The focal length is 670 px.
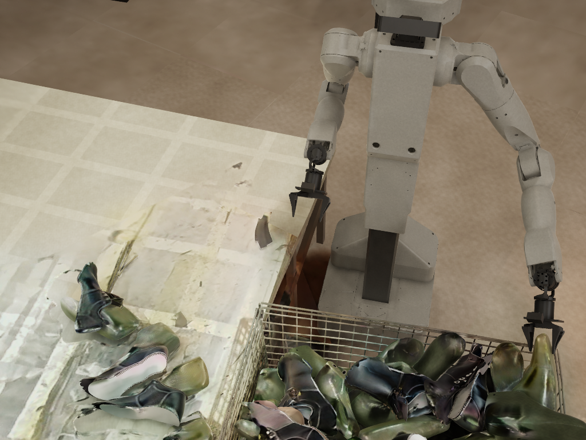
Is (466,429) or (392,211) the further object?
(392,211)

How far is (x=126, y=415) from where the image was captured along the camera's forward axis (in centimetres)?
220.8

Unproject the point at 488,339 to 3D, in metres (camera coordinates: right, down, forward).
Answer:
(0.622, 0.380, 2.117)

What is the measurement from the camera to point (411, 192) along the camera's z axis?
244.5 cm

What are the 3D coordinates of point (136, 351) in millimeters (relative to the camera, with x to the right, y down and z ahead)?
(-538, 451, 2286)

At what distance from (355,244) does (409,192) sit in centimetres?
64.6

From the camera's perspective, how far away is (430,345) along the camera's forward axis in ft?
7.097

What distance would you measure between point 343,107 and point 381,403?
1.055 m

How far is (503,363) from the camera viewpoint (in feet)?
6.784

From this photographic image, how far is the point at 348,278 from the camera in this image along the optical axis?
3.113 meters

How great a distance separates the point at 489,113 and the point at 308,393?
1.068 meters

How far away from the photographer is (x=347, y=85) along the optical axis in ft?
8.313

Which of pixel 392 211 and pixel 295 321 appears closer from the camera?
pixel 392 211

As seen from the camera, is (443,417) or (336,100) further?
(336,100)

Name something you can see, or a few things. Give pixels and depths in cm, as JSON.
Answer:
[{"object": "grey wire basket", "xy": [257, 313], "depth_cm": 222.3}]

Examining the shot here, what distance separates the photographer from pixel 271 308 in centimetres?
221.0

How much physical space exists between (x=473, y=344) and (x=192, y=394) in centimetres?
93.9

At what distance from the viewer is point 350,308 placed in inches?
118.24
